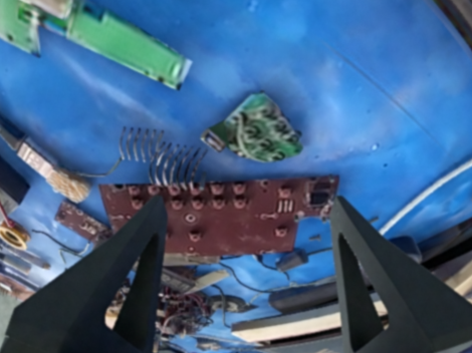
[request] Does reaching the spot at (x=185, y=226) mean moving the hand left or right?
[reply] Left.
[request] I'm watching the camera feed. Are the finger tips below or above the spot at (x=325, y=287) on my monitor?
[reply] Above.
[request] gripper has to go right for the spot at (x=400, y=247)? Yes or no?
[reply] Yes.
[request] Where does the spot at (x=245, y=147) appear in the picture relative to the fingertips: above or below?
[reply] Above.
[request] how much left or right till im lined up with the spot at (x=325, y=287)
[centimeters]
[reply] Right by 7.9 centimeters.
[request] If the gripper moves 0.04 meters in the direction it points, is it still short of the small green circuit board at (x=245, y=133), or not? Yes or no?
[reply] Yes.
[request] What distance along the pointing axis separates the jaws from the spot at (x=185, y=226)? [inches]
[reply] 1.6 inches.
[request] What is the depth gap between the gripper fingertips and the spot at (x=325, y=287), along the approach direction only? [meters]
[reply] 0.050 meters.
